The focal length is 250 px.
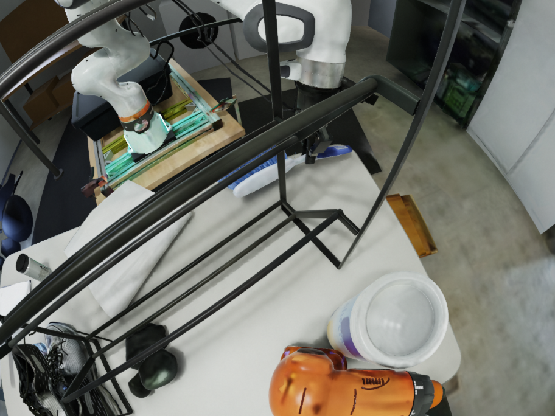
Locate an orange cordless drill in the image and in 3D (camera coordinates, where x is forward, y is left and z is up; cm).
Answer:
(307, 387), at (15.3, -2.2, -13.5)

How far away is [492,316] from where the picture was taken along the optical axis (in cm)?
103.5

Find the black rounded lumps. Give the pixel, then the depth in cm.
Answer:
(156, 378), 31.1 cm

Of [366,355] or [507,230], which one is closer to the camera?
[366,355]

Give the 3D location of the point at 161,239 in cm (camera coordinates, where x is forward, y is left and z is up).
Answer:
(46.5, 23.5, -6.4)

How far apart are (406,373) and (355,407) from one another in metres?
0.057

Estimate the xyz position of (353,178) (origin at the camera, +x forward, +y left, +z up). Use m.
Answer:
(0.558, -0.178, 0.068)

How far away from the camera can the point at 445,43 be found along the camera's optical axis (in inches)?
3.67

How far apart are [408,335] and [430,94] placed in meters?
0.224

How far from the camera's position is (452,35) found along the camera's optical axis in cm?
8.8

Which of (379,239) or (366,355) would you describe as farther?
(379,239)

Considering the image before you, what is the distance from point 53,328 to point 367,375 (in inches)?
24.14

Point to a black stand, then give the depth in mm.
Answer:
(118, 238), 99 mm

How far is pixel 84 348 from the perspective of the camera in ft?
1.177

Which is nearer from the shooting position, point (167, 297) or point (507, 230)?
point (167, 297)

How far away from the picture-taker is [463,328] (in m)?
1.039

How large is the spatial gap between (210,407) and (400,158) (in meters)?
0.470

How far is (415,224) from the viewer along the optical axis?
0.859 metres

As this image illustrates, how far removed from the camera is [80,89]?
1.550 ft

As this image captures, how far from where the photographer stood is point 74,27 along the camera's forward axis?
74mm
